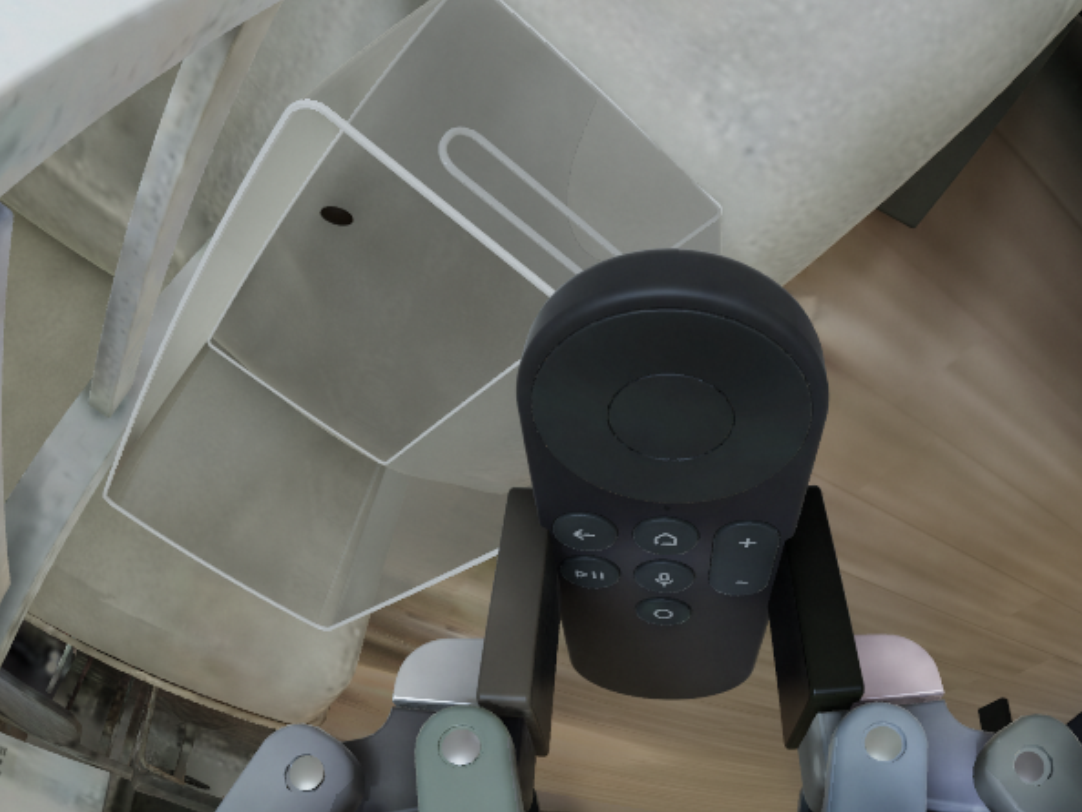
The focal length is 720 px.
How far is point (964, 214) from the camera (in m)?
0.80
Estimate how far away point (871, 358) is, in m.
0.97
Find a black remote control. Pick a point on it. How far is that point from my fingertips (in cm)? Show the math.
Where the fingertips would meet: at (665, 520), depth ≈ 11.7 cm
Black remote control: at (677, 416), depth ≈ 8.4 cm
Forward = object depth − fingertip depth = 8.4 − 11.7 = -3.3 cm
Right of the fingertips ≈ 0.1 cm
Down from the fingertips ≈ -2.0 cm
Straight-line distance = √(forward² + right² + down²) = √((-3.3)² + 0.1² + (-2.0)²) = 3.9 cm
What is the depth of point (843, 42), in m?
0.24
